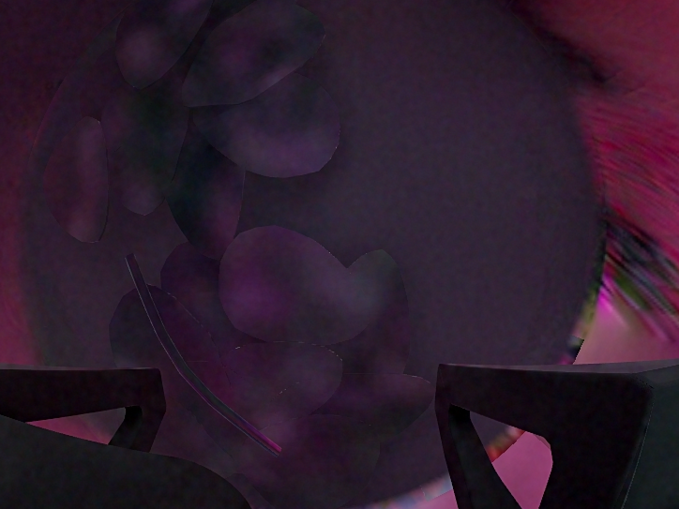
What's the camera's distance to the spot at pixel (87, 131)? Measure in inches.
About 4.8 inches.

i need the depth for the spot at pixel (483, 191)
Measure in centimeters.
It's 13.9 centimeters away.

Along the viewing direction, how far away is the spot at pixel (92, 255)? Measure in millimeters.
About 143 millimeters.

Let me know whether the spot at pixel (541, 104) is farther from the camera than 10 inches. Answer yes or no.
no

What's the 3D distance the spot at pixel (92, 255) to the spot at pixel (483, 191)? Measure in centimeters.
Close to 16.6 centimeters.

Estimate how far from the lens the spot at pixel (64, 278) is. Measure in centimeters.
Roughly 14.3 centimeters from the viewpoint.

